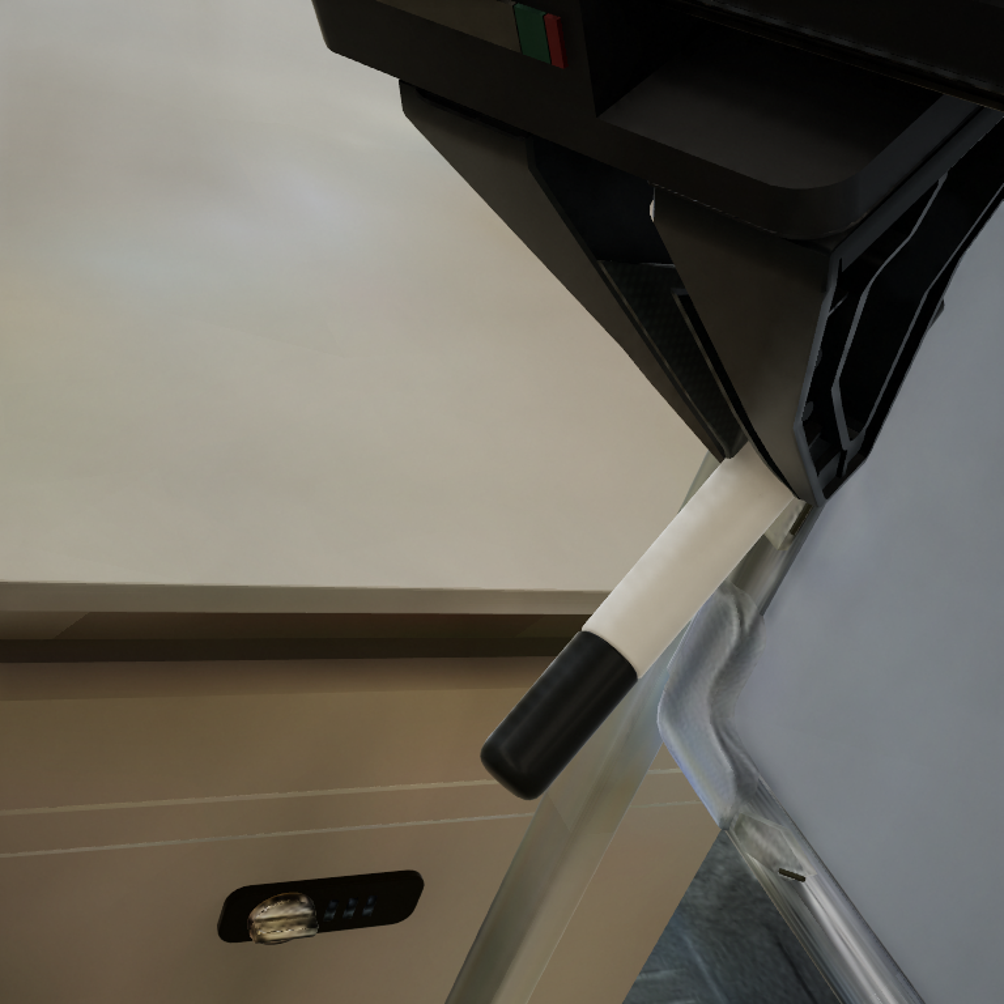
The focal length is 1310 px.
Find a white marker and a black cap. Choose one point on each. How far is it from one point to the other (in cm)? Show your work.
White marker: pixel (734, 517), depth ≈ 18.5 cm
Black cap: pixel (595, 686), depth ≈ 17.7 cm
Gap in the image plane ≈ 3.0 cm
Depth gap = 18.5 − 17.7 = 0.8 cm
Straight-line distance = √(gap in the image plane² + depth gap²) = √(3.0² + 0.8²) = 3.1 cm
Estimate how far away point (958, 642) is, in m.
0.265
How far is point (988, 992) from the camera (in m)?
0.254
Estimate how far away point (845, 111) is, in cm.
11.7
